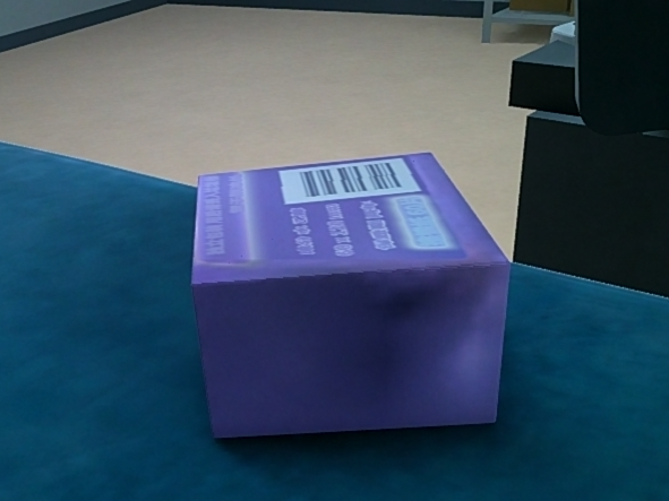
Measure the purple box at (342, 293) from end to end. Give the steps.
True span: about 6.7 cm
Edges: (193, 302), (508, 285)
Span in pixels = sqrt((508 - 193)^2 + (302 - 285)^2) = 315 px
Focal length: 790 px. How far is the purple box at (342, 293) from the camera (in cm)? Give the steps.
Distance = focal length * true span / span in pixels = 790 * 6.7 / 315 = 16.8 cm
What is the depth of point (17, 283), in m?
0.277
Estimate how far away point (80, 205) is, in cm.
33.3
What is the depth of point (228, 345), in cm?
17.9
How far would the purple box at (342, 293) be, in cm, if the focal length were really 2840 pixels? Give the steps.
Distance = focal length * true span / span in pixels = 2840 * 6.7 / 315 = 60.4 cm
